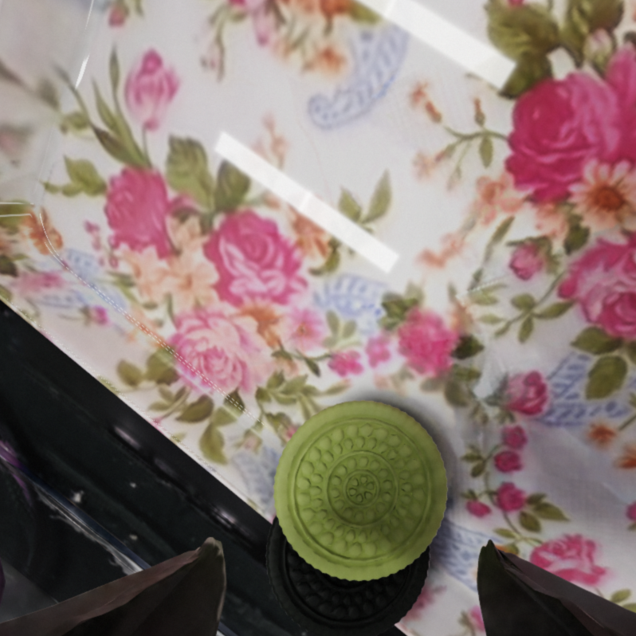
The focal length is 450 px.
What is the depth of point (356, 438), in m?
0.12
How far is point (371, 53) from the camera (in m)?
0.11
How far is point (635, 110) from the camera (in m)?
0.10
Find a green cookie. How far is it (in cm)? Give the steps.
Pixel: (387, 497)
Opposite edges: (360, 401), (360, 581)
Size in the image = 581 − 401 = 180 px
Actual size ≈ 4.5 cm
Depth = focal length × actual size / size in the image = 450 × 4.5 / 180 = 11.2 cm
